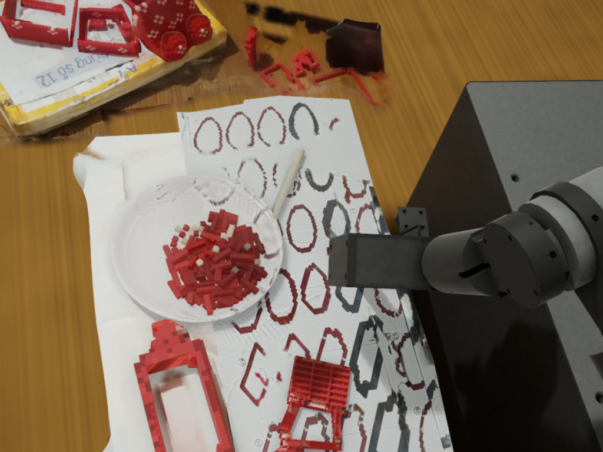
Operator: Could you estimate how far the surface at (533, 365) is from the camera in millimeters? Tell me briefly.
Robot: Around 687 millimetres.
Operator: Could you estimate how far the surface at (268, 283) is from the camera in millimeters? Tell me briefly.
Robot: Around 692 millimetres.
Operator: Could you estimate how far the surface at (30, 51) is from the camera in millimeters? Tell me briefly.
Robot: Around 1101 millimetres.
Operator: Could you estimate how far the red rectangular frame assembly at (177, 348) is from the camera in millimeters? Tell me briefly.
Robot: Around 630 millimetres.
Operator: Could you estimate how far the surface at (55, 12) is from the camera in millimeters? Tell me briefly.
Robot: Around 1151 millimetres.
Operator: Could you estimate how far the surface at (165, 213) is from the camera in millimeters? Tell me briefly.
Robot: Around 735 millimetres.
